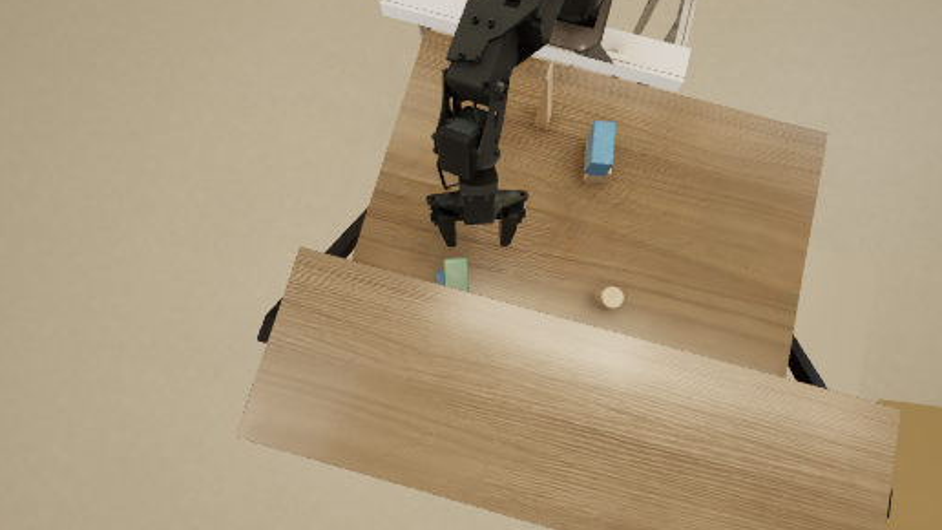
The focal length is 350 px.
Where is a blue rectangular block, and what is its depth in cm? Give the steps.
Location: (603, 165)
Edge pixels: (597, 175), (603, 121)
Span in pixels = sqrt((603 - 597)**2 + (175 - 121)**2) = 54 px
True span ~ 6.8 cm
Distance from the camera = focal length * true span / span in pixels = 350 * 6.8 / 54 = 44.1 cm
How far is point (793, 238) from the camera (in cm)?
50.1
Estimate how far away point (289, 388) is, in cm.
34.5
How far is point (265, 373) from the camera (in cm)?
34.7
